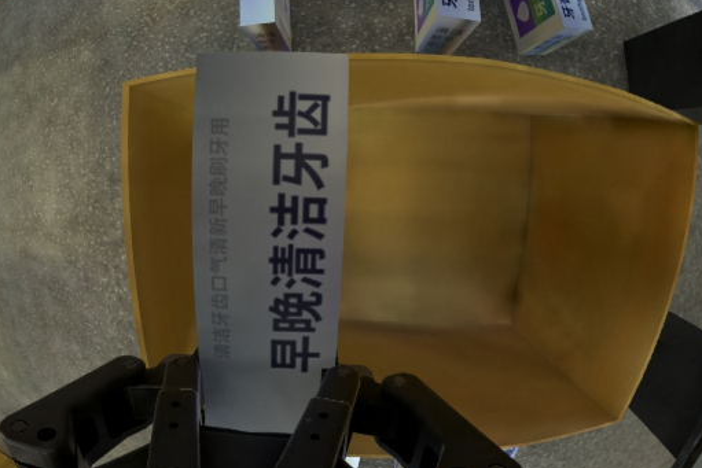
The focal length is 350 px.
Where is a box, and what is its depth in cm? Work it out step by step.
Pixel: (260, 159)
Edge pixels: (192, 240), (343, 243)
Size in the image = √((343 - 192)² + (243 - 240)²) = 151 px
True size ≈ 4.9 cm
Distance from the camera = focal length × true size / size in the image = 350 × 4.9 / 151 = 11.4 cm
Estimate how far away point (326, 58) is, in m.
0.104
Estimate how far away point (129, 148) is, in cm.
22.3
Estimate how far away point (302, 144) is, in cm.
10.8
